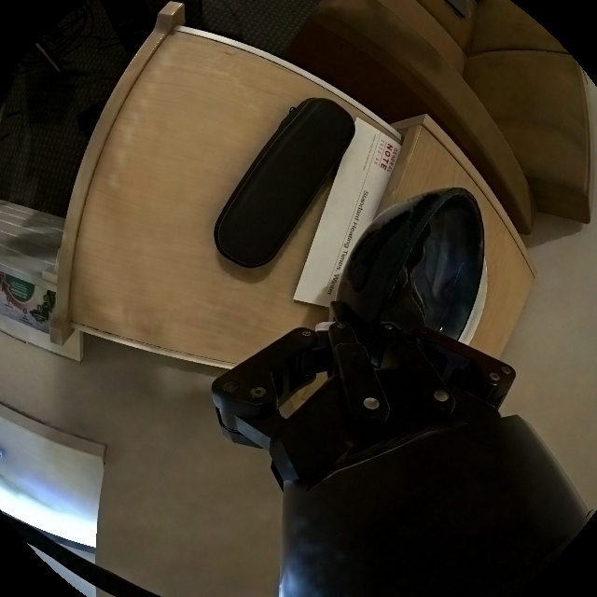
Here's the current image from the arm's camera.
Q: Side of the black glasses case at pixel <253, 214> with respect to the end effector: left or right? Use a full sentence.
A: Aligning the TCP with the black glasses case at pixel <253, 214> requires a shift to the left.
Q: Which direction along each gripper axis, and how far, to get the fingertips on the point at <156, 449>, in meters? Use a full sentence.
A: It's 0.216 meters to the left, 0.199 meters down and 0.005 meters forward in the gripper's frame.
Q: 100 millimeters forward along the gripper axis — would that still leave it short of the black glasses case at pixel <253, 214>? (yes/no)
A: No
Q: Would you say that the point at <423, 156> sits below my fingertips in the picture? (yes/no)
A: No.
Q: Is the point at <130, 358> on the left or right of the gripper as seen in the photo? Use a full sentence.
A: For alignment with the point at <130, 358>, the direction of travel is left.
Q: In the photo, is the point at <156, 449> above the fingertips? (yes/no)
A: No.
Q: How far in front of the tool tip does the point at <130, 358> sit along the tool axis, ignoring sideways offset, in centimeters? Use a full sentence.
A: The approach-axis offset between the TCP and the point at <130, 358> is 15.5 centimeters.
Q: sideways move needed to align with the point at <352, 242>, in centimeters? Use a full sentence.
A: The side-to-side move that centers the gripper on the point at <352, 242> is 2.5 centimeters to the right.
